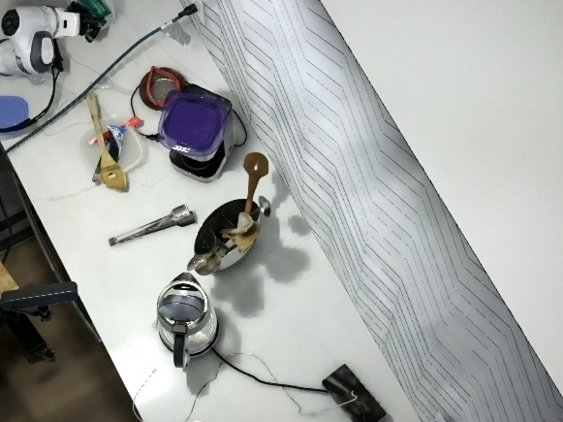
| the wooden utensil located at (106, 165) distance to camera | 396cm |
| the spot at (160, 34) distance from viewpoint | 415cm |
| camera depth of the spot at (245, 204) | 387cm |
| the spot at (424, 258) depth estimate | 288cm |
